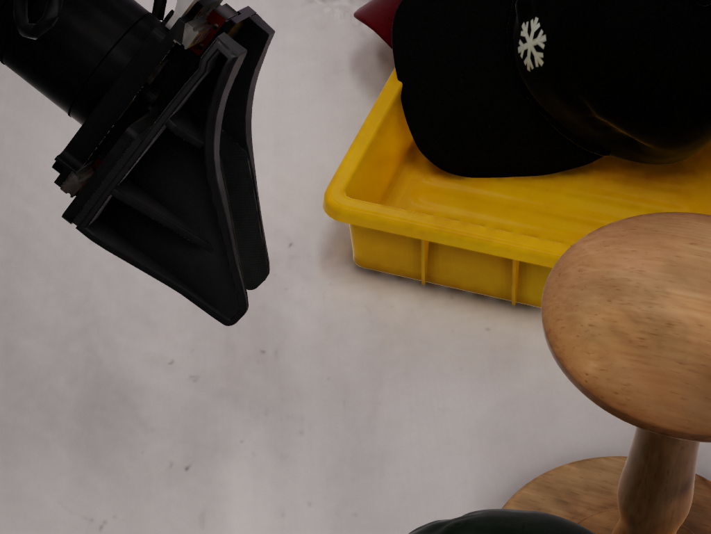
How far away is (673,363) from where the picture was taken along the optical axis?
494 mm

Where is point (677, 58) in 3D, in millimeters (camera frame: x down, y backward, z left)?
(-127, -801, -195)

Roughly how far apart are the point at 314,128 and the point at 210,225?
1.357ft

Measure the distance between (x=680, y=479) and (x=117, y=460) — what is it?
0.33 m

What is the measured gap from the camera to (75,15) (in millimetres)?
548

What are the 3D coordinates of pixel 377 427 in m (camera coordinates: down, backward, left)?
(0.093, -0.761, -0.013)

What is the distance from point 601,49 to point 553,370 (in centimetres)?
19.9

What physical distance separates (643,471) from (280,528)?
0.22m

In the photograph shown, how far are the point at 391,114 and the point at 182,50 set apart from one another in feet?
1.07

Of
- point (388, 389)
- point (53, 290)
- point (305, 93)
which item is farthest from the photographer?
point (305, 93)

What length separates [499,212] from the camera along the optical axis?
0.89 metres

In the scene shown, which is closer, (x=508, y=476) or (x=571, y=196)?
(x=508, y=476)

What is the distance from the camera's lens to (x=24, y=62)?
0.56 metres

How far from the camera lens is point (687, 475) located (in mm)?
582

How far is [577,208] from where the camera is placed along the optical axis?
2.908 ft

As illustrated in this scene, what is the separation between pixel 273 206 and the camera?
35.50 inches

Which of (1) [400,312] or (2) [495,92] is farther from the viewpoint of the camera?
(2) [495,92]

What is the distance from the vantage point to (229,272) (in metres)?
0.56

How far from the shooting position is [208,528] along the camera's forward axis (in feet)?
2.34

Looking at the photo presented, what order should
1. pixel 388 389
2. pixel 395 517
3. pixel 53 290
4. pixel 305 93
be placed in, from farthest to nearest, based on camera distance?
pixel 305 93 → pixel 53 290 → pixel 388 389 → pixel 395 517

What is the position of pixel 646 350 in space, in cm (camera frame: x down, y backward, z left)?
(3.1, -49.9, -11.0)

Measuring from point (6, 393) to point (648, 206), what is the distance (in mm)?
433
